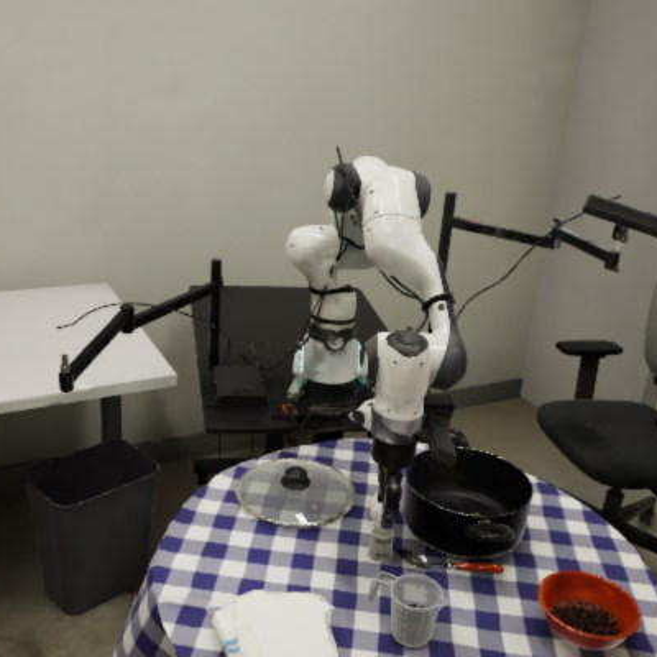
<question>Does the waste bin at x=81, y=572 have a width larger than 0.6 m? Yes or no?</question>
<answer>No.</answer>
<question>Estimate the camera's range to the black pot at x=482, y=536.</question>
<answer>1.38 m.</answer>
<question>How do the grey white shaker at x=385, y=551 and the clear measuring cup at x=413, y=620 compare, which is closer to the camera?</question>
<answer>The clear measuring cup.</answer>
